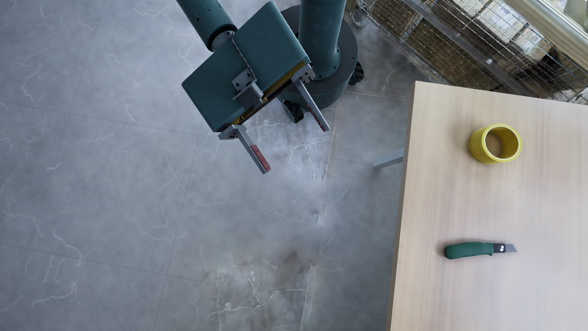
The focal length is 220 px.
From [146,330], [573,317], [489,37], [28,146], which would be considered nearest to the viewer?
[573,317]

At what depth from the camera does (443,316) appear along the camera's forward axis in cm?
50.7

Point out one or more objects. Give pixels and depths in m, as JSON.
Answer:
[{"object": "green utility knife", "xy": [479, 247], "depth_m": 0.507}, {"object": "grey wire mesh rack", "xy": [556, 23], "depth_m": 0.739}]

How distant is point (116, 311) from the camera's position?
1216 mm

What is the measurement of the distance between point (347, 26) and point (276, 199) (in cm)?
97.3

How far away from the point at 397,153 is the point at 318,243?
0.638 metres

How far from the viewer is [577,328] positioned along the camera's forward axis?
1.647 feet

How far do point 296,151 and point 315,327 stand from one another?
96.1 cm

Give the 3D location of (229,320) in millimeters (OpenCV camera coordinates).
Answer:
(-347, 836, 1207)

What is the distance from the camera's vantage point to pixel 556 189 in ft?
1.773

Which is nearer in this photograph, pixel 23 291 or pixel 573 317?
pixel 573 317

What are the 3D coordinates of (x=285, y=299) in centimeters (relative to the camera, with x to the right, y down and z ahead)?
(-4.8, 72.5, 121.9)

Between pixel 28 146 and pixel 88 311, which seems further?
pixel 28 146

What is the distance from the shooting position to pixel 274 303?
121.7cm

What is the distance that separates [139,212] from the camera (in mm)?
1281

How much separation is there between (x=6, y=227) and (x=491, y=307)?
2220 millimetres

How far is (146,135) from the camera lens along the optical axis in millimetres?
1337

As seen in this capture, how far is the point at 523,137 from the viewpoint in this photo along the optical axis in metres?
0.557
